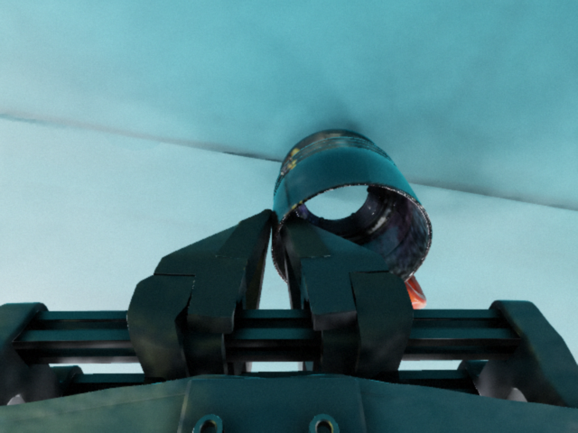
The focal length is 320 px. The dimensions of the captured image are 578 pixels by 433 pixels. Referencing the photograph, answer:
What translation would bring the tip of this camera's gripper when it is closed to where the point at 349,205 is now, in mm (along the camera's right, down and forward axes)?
(51, -9, 71)

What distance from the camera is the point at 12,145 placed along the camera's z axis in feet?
0.682

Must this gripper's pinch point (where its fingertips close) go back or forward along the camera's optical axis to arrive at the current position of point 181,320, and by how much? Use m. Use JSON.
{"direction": "back", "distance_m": 0.084}

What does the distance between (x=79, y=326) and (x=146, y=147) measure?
147mm

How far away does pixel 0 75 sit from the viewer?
0.184m

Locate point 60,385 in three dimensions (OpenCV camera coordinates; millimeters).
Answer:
(-70, 52, 98)

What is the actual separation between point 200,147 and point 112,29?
0.076m

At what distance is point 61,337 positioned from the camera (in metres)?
0.083

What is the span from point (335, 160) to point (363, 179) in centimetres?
2.0

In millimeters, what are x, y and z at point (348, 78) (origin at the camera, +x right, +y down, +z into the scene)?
(34, -80, 187)

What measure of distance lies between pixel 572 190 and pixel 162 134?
11.28 inches

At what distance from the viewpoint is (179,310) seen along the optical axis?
0.260 feet

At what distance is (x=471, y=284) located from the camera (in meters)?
0.285

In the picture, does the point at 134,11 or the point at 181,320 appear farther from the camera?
the point at 134,11

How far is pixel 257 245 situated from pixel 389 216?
10.0cm

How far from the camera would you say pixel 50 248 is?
0.846 feet

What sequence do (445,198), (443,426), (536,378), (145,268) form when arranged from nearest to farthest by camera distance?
(443,426) < (536,378) < (445,198) < (145,268)

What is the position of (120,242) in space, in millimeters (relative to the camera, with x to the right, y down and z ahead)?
(-133, 20, 255)

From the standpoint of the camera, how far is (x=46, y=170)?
0.717ft

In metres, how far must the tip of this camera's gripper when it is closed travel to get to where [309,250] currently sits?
0.065

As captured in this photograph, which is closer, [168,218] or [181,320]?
[181,320]

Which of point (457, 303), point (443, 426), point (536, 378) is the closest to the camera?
point (443, 426)

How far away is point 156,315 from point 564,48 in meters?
0.240

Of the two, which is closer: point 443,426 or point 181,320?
point 443,426

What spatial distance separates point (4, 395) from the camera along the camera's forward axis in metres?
0.078

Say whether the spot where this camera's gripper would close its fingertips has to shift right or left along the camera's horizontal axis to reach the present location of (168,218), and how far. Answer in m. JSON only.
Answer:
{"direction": "left", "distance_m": 0.084}

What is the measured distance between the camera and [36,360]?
0.086 m
